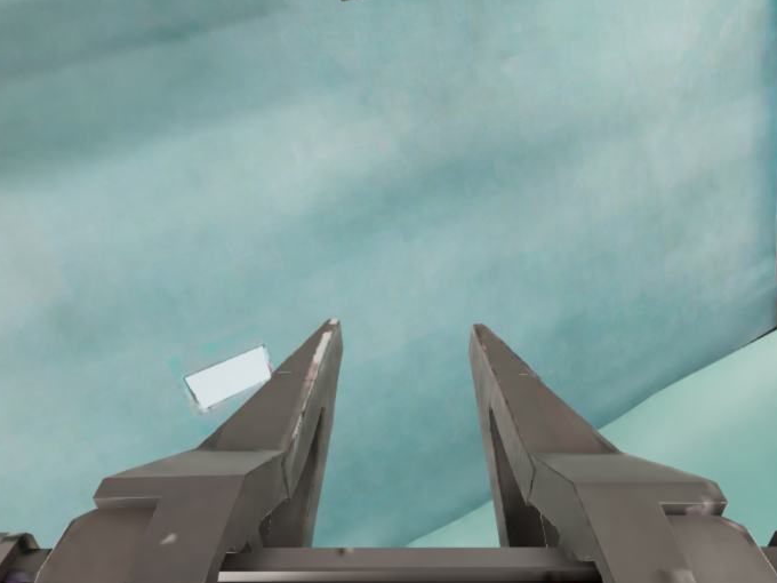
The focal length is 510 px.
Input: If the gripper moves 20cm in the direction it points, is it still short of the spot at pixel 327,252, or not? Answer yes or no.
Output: no
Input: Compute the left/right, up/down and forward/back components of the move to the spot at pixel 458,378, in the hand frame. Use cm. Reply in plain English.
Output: Measured from the fingertips in the gripper frame, the spot at pixel 458,378 lies 3.2cm right, 10.1cm down and 12.1cm forward.
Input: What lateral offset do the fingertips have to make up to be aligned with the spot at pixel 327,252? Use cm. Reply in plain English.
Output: Laterally, the spot at pixel 327,252 lies away from the gripper tips by 4.0cm left.
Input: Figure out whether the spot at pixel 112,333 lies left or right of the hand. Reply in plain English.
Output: Relative to the end effector, the spot at pixel 112,333 falls on the left.
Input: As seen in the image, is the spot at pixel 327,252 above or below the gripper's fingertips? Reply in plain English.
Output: The spot at pixel 327,252 appears above the gripper's fingertips in the image.
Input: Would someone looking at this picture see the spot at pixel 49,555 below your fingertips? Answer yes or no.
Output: Yes.
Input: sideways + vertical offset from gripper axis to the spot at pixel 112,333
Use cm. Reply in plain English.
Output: To line the gripper up with the spot at pixel 112,333 in its own frame, it should move 12.7cm left and 2.2cm down.
